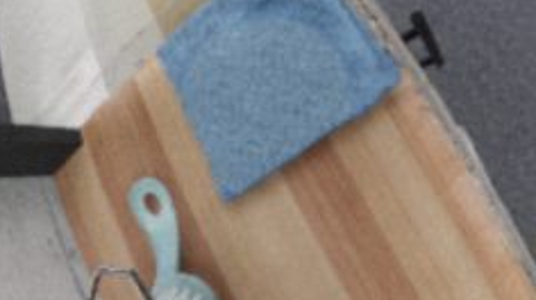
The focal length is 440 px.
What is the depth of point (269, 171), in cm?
21.6
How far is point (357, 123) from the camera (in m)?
0.207
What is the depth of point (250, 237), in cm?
22.5
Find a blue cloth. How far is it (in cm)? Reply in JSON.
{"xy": [255, 32], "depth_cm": 22.1}
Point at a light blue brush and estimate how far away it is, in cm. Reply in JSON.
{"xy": [171, 287], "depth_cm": 22.1}
